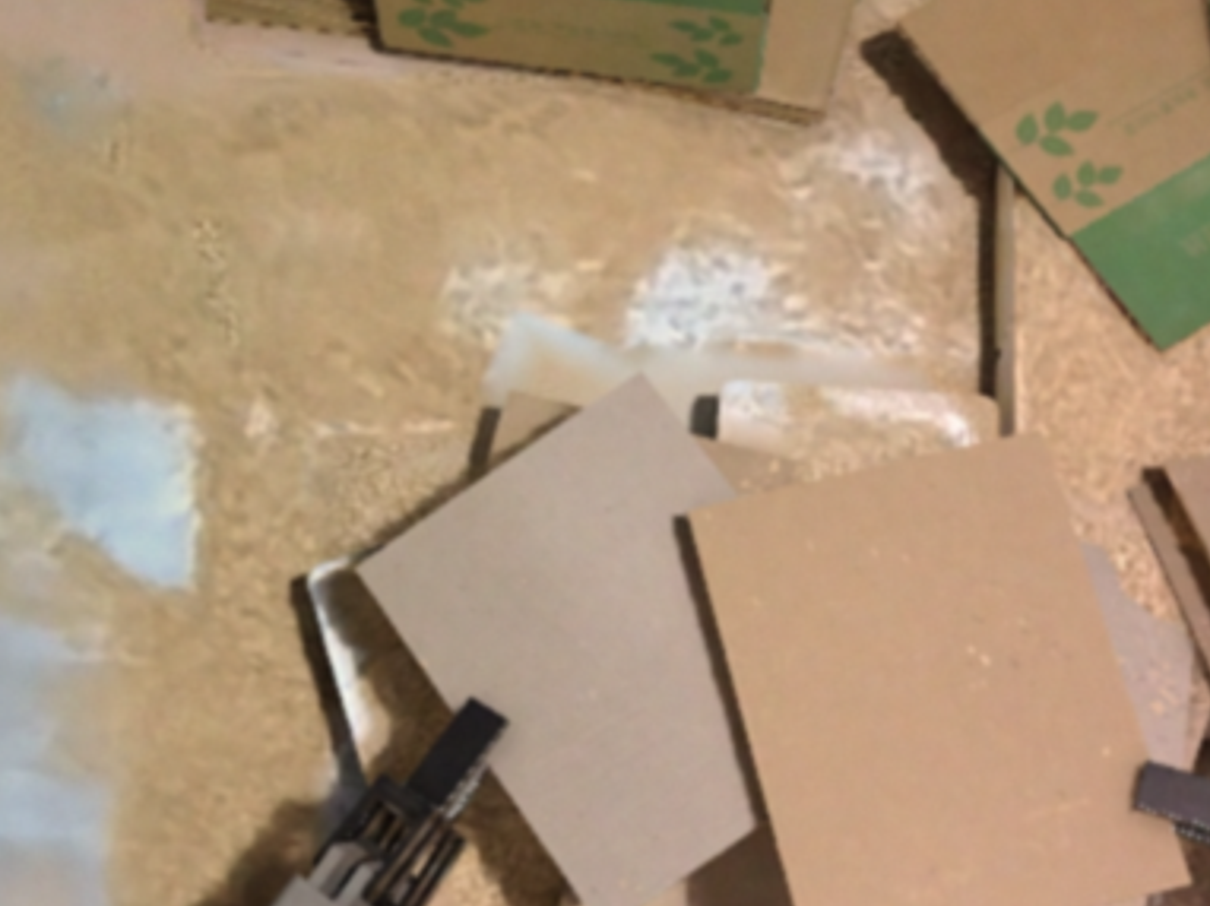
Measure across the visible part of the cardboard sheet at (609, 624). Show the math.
Actual span ≈ 23.1 cm
Endpoints: (501, 466), (750, 831)
Span in pixels = √((750 - 501)² + (831 - 466)²) = 442 px
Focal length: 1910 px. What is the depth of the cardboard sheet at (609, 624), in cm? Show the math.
Distance from the camera = focal length · actual span / span in pixels = 1910 · 23.1 / 442 = 99.8 cm
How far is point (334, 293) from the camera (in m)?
1.24
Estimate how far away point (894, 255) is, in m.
1.25
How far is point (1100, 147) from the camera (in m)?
1.19
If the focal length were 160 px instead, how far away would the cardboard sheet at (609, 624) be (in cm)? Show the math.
Distance from the camera = focal length · actual span / span in pixels = 160 · 23.1 / 442 = 8.4 cm
